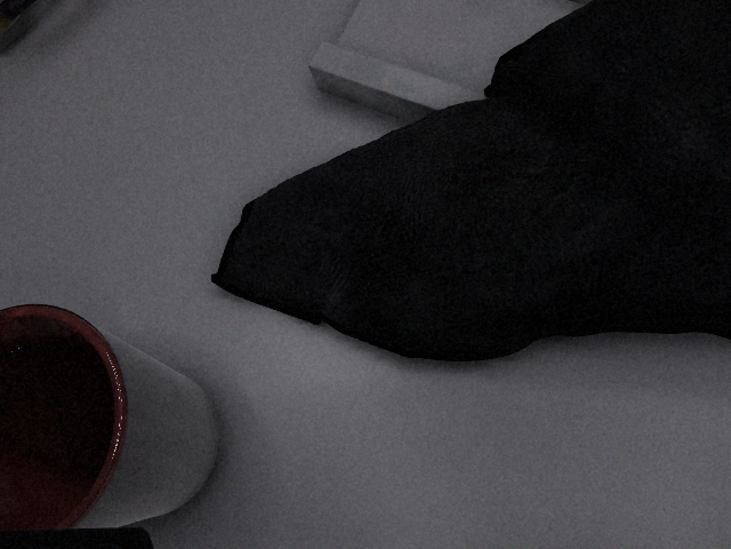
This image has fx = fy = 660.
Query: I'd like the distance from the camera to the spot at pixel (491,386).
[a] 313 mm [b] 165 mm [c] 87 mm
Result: [a]
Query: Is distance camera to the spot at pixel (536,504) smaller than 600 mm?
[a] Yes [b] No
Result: [a]
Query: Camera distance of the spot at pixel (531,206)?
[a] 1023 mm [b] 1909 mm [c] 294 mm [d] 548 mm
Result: [c]
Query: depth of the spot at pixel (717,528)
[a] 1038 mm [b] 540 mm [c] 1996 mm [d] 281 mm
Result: [d]
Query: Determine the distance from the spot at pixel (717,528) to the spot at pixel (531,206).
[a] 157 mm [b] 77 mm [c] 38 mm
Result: [a]
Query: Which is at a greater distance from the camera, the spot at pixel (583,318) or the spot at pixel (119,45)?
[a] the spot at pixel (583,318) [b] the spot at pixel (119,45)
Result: [b]
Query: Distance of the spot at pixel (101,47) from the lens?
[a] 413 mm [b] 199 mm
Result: [a]
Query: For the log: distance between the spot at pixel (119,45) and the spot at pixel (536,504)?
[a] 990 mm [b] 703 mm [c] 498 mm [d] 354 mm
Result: [d]
